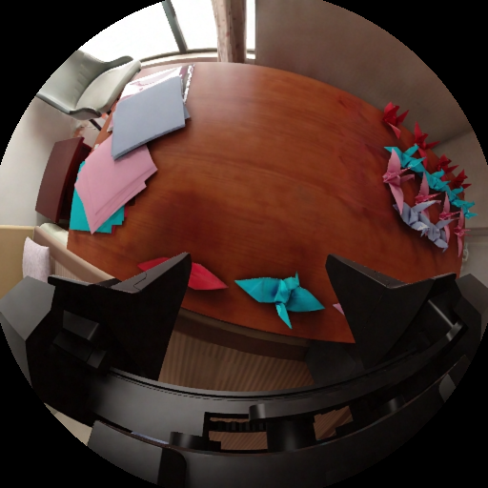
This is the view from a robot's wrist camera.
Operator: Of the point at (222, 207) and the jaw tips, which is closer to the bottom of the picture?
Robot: The jaw tips.
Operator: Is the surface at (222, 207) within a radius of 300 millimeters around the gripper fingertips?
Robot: Yes.
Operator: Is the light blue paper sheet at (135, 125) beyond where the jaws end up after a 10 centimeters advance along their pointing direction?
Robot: Yes.
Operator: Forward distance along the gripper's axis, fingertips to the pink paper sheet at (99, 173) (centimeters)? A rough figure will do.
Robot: 18 centimeters.
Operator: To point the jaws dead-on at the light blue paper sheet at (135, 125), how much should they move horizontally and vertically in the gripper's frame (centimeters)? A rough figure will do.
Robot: Left: 21 centimeters and up: 16 centimeters.
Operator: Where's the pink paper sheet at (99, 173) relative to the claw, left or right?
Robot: Left.
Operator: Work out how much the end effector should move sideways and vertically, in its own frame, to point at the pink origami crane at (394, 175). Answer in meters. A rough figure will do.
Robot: Right: 0.24 meters and up: 0.07 meters.
